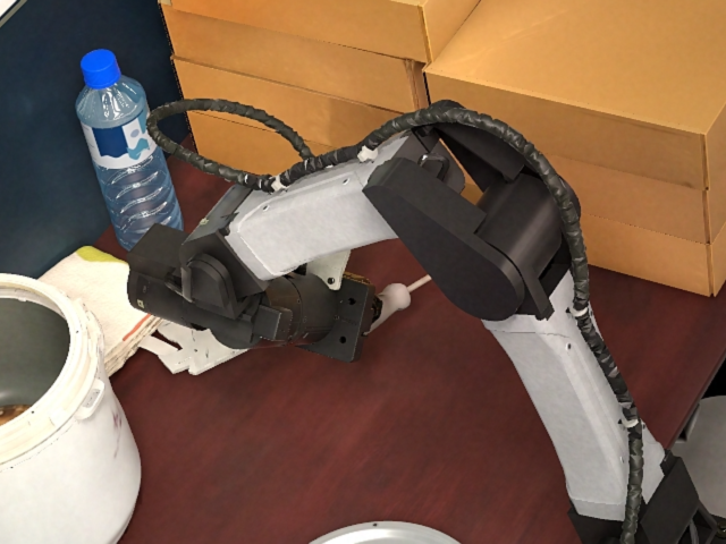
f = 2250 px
Give the depth of the spot at column 193, row 503 relative to the camera. Give it in m. Just the number.
1.88
Please compute the straight-line distance between the spot at column 34, row 371 and the cardboard box at column 357, row 78. Give it in m. Just the number.
0.39
Estimate the distance between the camera and the cardboard box at column 357, row 78. Give it in m. Just the number.
2.00
I'd like the distance from the camera to the spot at column 478, row 18. Give it in m. Just the number.
1.97
Of the spot at column 34, row 371 and the spot at column 562, row 390, which has the smaller depth?
spot at column 562, row 390
the depth at the spot at column 653, row 295? Give it in m. Just the number.
1.96
Need depth of the spot at column 243, row 515 from the camera. Give it in m. Just the number.
1.86
How far apart are the spot at column 243, row 515 and the spot at column 137, row 296 in real space, point to point? Give it in m. Just the number.
0.24
